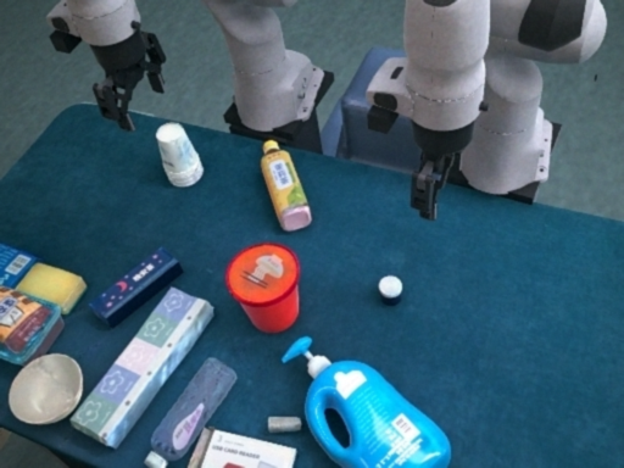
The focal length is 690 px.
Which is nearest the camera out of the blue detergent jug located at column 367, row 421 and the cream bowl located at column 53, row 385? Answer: the blue detergent jug
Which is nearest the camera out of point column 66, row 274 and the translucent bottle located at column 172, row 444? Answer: the translucent bottle located at column 172, row 444
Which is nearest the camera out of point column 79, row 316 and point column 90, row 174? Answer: point column 79, row 316
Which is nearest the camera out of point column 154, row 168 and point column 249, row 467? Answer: point column 249, row 467
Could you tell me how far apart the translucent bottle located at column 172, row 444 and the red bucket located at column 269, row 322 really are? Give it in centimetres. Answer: 24.5 cm
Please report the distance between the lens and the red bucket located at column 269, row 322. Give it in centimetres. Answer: 114.4 cm
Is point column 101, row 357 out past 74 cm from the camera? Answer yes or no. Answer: yes
